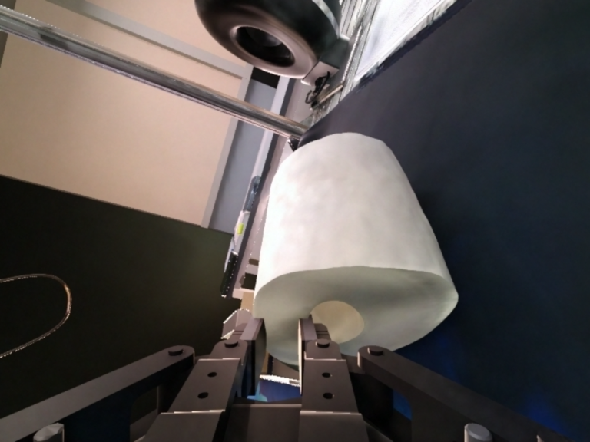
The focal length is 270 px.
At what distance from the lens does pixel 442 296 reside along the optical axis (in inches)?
4.67

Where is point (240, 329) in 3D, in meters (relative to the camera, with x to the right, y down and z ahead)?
(-0.026, 0.052, 0.131)

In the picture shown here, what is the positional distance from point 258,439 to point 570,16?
8.22 inches

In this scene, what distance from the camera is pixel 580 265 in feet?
0.33

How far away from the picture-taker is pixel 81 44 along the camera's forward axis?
18.34 inches

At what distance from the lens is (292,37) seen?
0.41 m

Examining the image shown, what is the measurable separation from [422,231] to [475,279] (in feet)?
0.14

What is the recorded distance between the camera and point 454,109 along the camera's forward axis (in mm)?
184

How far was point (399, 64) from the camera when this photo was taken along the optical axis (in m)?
0.28

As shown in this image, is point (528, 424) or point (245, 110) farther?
point (245, 110)

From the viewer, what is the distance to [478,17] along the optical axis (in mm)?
186

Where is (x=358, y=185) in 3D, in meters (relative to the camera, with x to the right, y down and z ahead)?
(0.032, -0.018, 0.139)

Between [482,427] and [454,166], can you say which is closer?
[482,427]

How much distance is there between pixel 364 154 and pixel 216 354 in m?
0.13

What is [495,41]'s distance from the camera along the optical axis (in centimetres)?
16.6

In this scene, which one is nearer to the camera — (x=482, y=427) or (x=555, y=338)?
(x=482, y=427)

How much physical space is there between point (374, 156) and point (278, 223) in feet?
0.23
